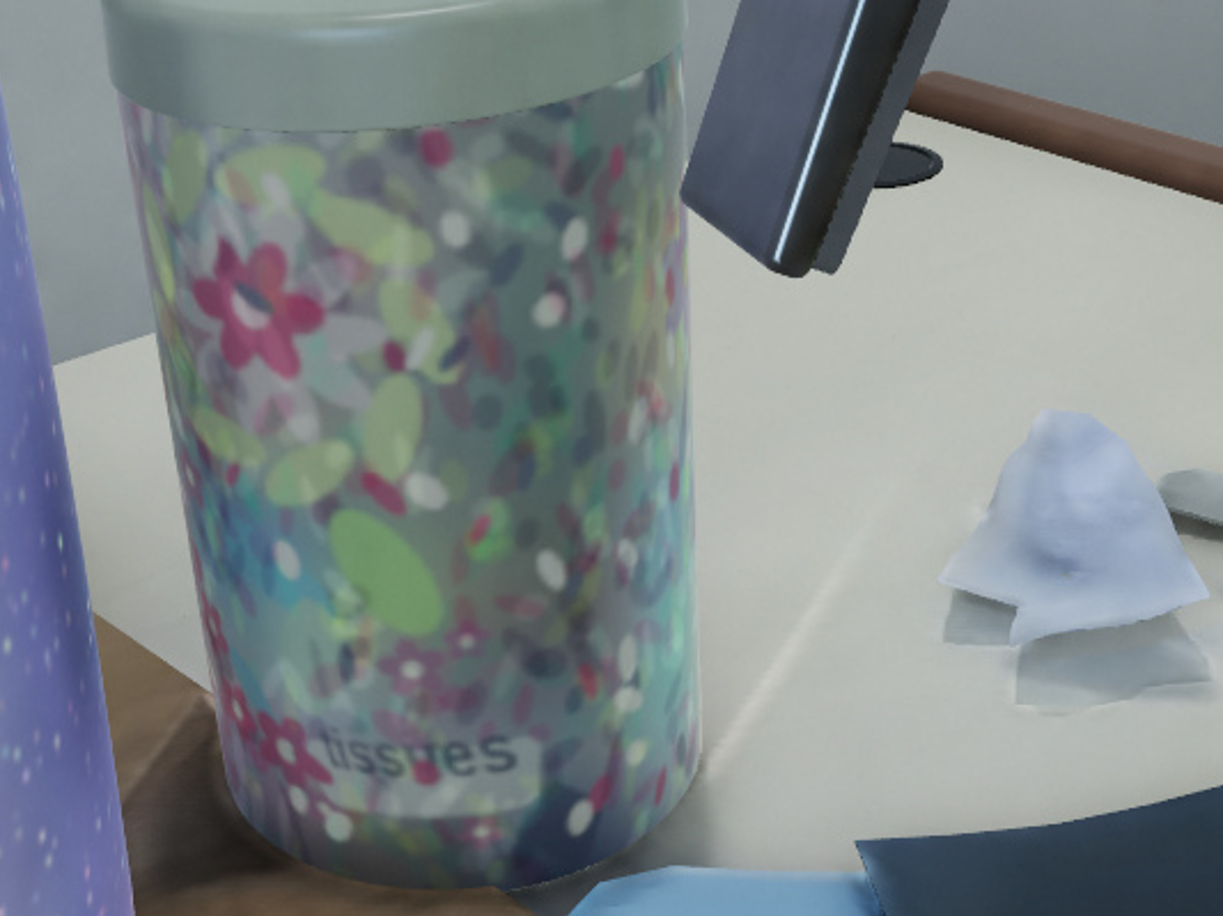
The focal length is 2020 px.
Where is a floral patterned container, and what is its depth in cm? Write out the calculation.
Pixel: (400, 453)
Opposite edges: (181, 503), (694, 455)
Apparent size = sqrt((694 - 181)**2 + (503 - 455)**2) = 515 px
Physical size ~ 9.0 cm
Distance from the camera = focal length * physical size / apparent size = 2020 * 9.0 / 515 = 35.3 cm
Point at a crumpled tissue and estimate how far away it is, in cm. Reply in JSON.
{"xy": [1077, 524], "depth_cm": 43.9}
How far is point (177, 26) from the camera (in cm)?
30.0
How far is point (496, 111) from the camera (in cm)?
29.7
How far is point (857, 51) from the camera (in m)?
0.137
